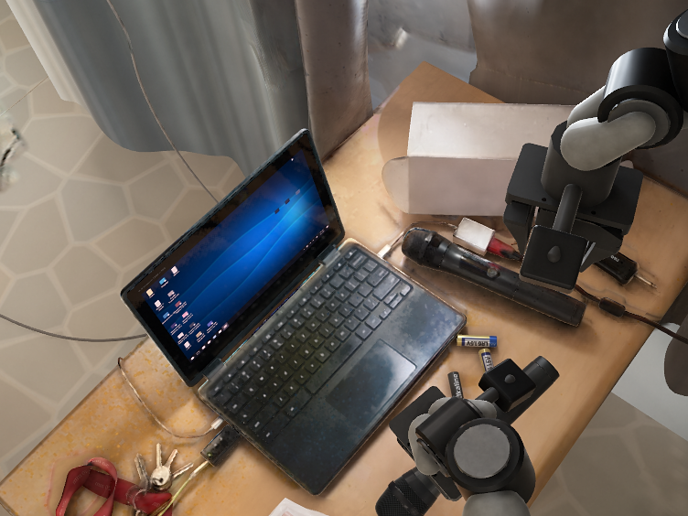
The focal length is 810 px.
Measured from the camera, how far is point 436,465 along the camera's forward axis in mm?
701

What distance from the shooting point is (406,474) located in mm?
882

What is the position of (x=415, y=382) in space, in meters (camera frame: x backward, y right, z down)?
(-1.007, 0.089, 0.156)

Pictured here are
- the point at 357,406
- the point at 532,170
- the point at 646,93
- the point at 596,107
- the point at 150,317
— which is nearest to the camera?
the point at 646,93

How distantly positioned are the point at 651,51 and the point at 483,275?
50.7 cm

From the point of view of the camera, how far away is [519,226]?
68.2 cm

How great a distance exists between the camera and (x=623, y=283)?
3.470ft

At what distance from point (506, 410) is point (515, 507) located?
204 millimetres

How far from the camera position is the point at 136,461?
98.9 centimetres

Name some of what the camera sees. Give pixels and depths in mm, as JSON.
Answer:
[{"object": "black microphone", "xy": [455, 259], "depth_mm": 1060}, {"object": "white adapter", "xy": [472, 234], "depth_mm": 1104}, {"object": "black laptop", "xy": [360, 365], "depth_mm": 1023}, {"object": "red lanyard", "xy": [120, 488], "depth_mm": 978}]

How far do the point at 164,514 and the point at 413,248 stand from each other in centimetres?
45.5

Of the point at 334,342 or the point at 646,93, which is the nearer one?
the point at 646,93

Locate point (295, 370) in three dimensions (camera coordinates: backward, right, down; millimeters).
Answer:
(-1027, -62, 142)

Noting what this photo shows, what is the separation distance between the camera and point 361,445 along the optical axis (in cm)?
97.3

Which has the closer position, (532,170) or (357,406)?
(532,170)

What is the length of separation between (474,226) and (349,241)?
172mm

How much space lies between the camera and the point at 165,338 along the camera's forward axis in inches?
37.50

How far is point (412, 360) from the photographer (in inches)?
40.14
